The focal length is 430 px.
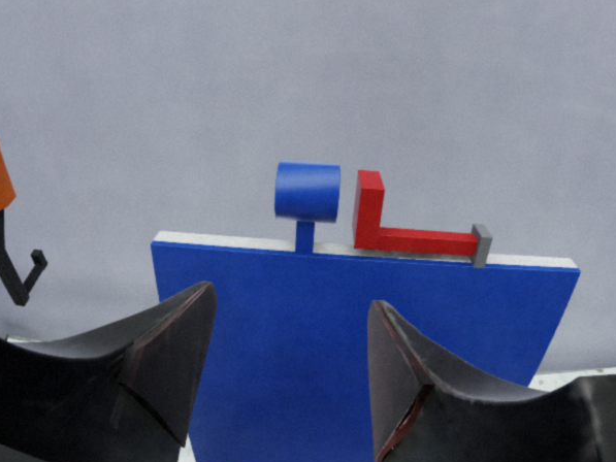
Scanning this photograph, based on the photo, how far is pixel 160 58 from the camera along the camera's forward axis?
34.9cm

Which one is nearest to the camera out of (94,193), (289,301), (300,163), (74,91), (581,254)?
(300,163)

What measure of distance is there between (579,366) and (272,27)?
0.695 m

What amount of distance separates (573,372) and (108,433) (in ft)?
2.409

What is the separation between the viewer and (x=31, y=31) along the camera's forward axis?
326 mm

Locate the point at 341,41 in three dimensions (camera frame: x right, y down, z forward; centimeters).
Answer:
(2.7, -15.9, 33.8)

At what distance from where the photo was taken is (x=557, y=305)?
0.200 meters

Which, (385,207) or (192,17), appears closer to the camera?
(192,17)

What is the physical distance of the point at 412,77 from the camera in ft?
1.160

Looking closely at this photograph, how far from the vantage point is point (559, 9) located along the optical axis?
300 millimetres

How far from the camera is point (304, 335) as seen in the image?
0.214 m

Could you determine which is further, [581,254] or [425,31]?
[581,254]

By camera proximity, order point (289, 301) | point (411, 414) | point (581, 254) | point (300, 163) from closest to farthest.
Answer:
point (411, 414) → point (300, 163) → point (289, 301) → point (581, 254)

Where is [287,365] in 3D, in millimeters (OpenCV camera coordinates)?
(-11, 72, 224)

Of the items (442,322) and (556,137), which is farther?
(556,137)

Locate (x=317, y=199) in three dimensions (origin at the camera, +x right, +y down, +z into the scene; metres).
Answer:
(0.004, -0.013, 0.174)

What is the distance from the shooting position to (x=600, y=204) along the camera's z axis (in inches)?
16.62

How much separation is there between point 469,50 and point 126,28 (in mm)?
302

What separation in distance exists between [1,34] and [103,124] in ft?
0.496

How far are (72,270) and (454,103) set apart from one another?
0.499 m

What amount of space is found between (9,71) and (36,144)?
8.7cm

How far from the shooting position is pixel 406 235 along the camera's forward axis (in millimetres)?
188

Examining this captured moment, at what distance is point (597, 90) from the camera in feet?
1.120
